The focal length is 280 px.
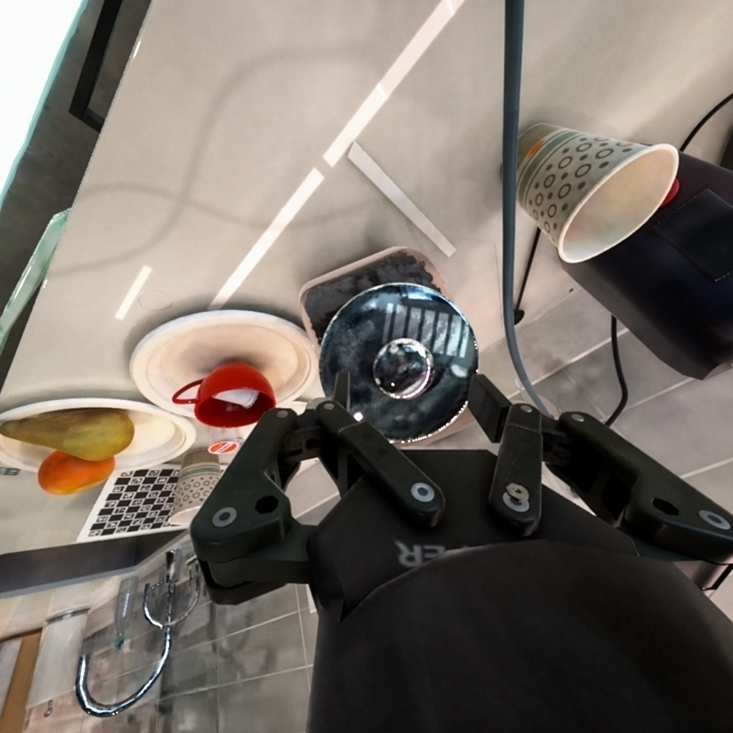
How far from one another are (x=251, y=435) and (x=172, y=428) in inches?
17.81

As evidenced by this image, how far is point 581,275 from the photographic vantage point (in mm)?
382

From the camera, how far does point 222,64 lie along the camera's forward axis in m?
0.176

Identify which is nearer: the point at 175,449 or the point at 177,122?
the point at 177,122

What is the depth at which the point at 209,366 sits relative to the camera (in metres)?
0.369

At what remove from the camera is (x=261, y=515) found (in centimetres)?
7.2

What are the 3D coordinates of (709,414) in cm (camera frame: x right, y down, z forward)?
(46.3, 6.4, 38.3)

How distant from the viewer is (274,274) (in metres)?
0.300

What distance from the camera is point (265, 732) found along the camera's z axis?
2.220 ft

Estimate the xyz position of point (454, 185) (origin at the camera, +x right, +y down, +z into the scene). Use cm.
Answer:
(8.9, -18.2, 28.6)

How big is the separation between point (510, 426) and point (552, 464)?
0.137 ft

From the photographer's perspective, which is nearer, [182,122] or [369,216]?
[182,122]

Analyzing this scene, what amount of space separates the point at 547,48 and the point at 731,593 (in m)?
0.603

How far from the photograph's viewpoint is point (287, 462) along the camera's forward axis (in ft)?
0.383

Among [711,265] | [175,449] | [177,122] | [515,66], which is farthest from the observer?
[175,449]

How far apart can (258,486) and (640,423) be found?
55.9 centimetres

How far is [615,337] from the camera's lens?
15.95 inches
